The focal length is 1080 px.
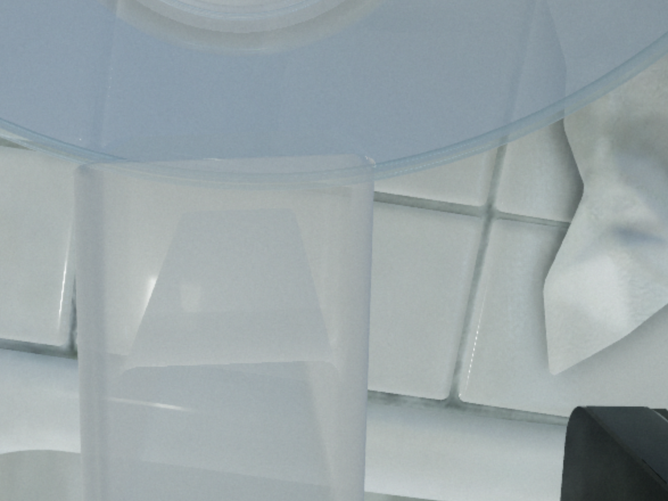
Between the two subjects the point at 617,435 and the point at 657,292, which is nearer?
the point at 617,435

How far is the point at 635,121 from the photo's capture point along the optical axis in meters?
0.296

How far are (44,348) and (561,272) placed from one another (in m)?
0.147

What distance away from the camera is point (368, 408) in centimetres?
31.6

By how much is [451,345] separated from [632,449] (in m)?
0.239

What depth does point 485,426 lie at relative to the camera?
1.046ft

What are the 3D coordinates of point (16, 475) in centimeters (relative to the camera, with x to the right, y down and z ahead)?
(-14.9, 10.5, 49.4)

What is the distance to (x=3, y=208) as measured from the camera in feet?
0.974

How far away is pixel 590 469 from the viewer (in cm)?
8.3

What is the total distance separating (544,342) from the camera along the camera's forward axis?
0.316 meters

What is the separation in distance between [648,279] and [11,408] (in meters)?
0.181

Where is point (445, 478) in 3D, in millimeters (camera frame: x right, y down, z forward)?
(33, 67, 319)

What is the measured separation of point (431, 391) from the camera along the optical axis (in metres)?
0.316

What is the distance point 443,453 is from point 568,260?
67 mm

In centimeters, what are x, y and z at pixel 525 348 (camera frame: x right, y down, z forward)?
(5.5, 2.8, 31.6)

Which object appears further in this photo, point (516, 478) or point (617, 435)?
point (516, 478)

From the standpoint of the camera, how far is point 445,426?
0.317m

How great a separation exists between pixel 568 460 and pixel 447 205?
222 mm

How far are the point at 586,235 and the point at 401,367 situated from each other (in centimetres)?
6.3

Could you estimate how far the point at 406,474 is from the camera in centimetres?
31.8
